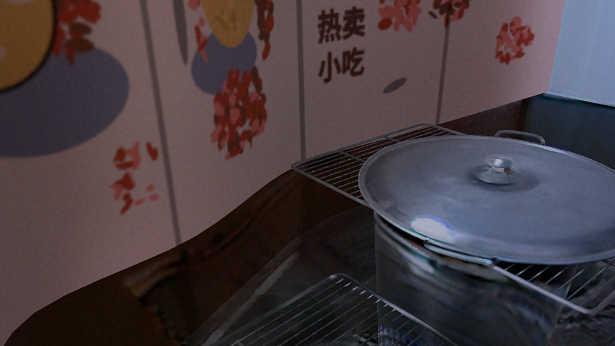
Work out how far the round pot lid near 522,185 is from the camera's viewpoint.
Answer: It's roughly 0.799m from the lens.
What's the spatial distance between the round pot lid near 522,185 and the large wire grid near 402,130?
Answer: roughly 0.347m
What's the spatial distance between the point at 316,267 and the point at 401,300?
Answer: Around 0.465m, point to point.
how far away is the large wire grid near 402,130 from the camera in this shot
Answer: About 1.099m.
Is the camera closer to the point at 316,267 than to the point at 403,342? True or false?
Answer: false
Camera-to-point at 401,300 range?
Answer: Approximately 0.835m.
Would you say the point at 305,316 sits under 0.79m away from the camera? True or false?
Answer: false
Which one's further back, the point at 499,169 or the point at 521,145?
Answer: The point at 521,145 is the farther one.
